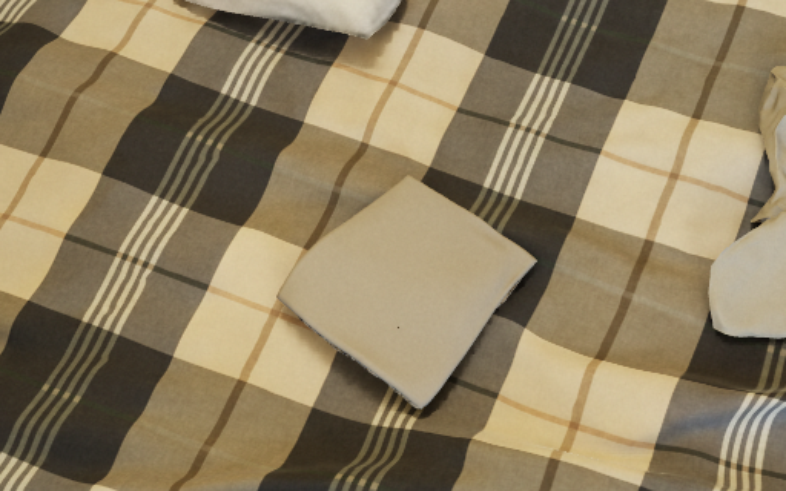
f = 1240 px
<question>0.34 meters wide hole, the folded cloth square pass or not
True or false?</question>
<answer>True</answer>
